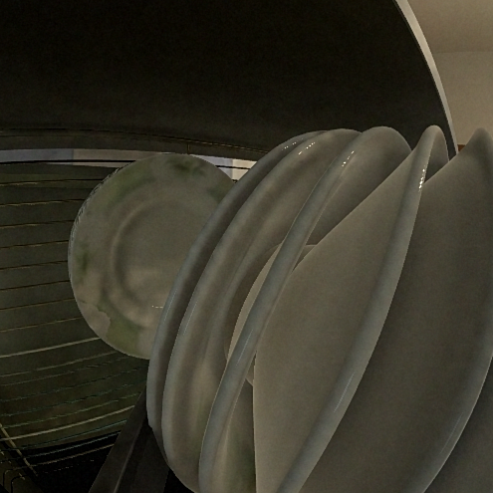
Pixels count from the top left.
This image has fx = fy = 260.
Input: How much further along its pointing direction must the tool tip go to reach the level of the surface at (x=194, y=103)? Tell me briefly.
Output: 9.8 cm along the approach axis.
Input: how do i move the hand so it points straight at the surface at (x=194, y=103), left/right and up/down
Answer in a sentence.
Output: Move 3.2 cm left and 13.1 cm up to align with the surface at (x=194, y=103).
Input: Give the along-axis distance from the fingertip plane to the surface at (x=265, y=66). Tell me briefly.
Output: 4.6 cm in the pointing direction.
Input: To point the jaws dead-on at the surface at (x=225, y=188), how much should they move horizontally and vertically in the tool frame? Answer in a sentence.
Output: Move 2.1 cm left and 7.2 cm up.
Input: What's the sideways correction so the jaws line up with the surface at (x=265, y=66)? Answer in a sentence.
Output: It's 1.0 cm right.
